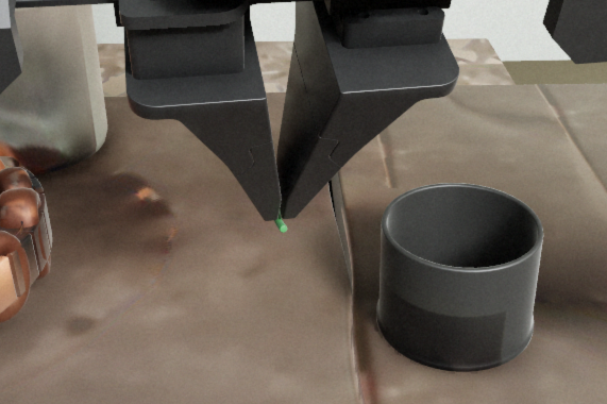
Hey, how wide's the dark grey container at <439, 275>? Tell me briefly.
For the dark grey container at <439, 275>, the width is 5.6 cm.

